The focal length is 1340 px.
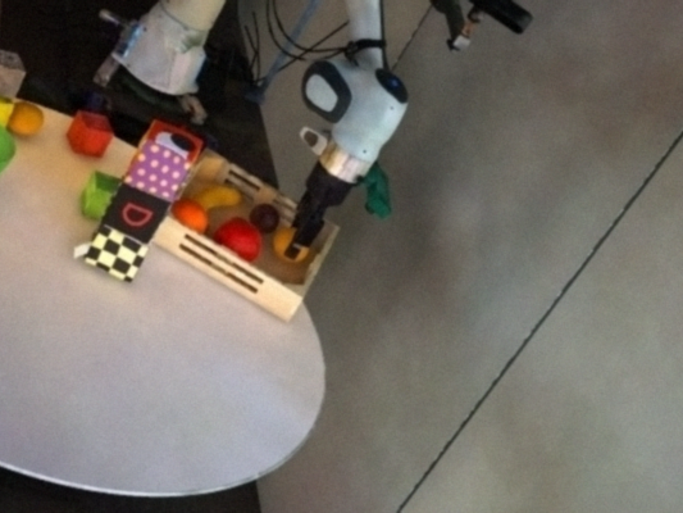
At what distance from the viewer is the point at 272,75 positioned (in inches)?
114.30

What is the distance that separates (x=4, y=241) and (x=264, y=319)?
43.6cm

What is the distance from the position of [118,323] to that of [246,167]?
764mm

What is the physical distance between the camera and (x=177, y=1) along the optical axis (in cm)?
253.5

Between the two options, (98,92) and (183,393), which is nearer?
(183,393)

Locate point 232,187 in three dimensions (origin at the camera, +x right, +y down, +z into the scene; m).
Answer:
(-0.197, -0.124, 2.422)

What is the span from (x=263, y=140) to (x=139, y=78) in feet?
1.035

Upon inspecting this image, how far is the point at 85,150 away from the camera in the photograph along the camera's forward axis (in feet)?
7.459

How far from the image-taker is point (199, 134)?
2595mm

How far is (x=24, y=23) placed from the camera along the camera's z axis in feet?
8.657

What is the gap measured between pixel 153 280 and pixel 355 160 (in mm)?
388

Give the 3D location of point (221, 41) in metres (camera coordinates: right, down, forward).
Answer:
(-0.271, -0.483, 3.006)

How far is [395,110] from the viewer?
7.074 ft

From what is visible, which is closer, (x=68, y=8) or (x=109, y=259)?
(x=109, y=259)

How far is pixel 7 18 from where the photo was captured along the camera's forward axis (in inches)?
102.98

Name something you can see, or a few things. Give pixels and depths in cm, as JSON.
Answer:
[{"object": "yellow orange fruit", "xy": [285, 235], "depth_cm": 229.8}, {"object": "grey block", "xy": [9, 69], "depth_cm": 215.4}, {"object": "yellow lemon", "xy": [23, 118], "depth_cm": 219.7}]

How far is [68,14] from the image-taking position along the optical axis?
274.7cm
